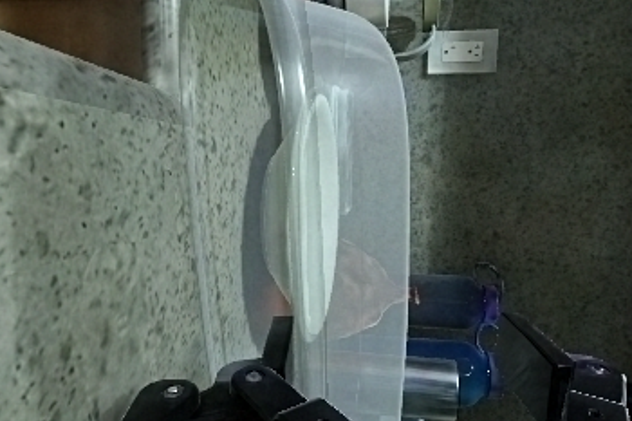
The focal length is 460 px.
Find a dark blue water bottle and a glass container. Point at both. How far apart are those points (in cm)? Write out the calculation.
Dark blue water bottle: pixel (448, 293), depth ~ 74.5 cm
Glass container: pixel (419, 4), depth ~ 69.4 cm
Gap in the image plane ~ 44.7 cm
Depth gap = 74.5 - 69.4 = 5.1 cm
Total distance = sqrt(gap in the image plane**2 + depth gap**2) = sqrt(44.7**2 + 5.1**2) = 45.0 cm
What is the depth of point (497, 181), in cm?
80.6
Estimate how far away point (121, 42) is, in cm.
26.4
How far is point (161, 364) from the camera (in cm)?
22.0
